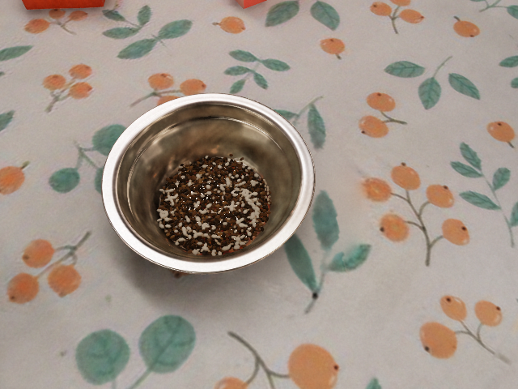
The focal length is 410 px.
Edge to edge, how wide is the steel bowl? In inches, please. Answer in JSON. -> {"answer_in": 5.3}
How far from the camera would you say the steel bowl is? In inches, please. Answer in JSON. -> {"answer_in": 10.4}
